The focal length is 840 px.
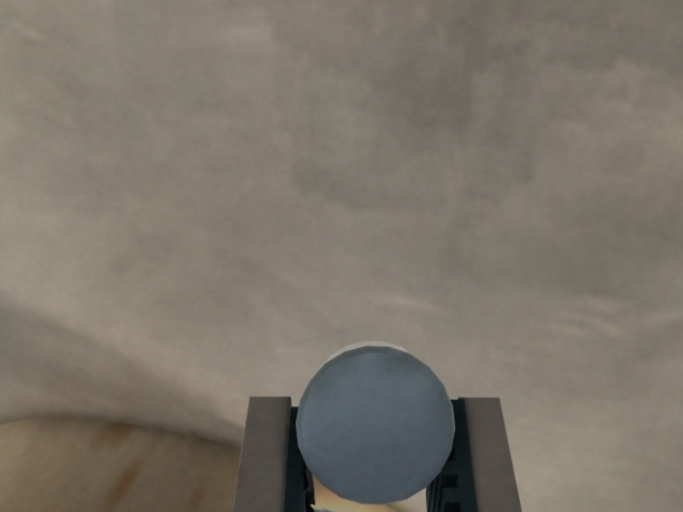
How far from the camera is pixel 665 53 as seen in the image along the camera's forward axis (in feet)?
0.37

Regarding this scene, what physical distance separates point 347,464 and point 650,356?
0.09 metres

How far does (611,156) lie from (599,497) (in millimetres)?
134

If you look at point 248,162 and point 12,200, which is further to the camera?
point 12,200

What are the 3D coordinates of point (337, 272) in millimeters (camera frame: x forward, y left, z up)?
(173, 1, -3)

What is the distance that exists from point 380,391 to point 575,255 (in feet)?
0.19

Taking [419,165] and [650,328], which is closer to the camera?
[419,165]

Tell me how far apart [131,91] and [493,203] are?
6.5 centimetres

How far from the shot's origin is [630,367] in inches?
6.95

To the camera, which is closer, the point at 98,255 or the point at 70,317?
the point at 98,255

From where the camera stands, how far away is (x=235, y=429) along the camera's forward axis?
0.25 m

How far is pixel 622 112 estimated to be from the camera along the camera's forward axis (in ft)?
0.40

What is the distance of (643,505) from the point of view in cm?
22.9

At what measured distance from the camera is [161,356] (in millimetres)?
223

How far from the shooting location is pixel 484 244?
0.15 meters

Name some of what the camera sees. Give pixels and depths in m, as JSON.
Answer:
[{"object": "small blue cylinder", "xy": [365, 394], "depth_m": 0.109}]

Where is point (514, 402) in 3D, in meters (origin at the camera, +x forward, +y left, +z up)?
(0.200, -0.041, -0.035)

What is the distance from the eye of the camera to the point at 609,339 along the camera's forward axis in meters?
0.17
